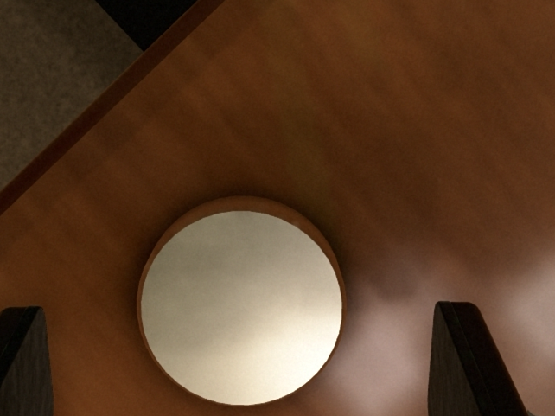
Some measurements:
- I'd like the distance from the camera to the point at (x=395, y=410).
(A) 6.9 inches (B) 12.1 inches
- A
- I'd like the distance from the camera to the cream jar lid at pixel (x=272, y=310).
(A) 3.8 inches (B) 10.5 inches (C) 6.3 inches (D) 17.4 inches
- C
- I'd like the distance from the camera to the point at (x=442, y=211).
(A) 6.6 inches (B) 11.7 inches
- A
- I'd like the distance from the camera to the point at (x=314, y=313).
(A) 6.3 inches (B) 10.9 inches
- A
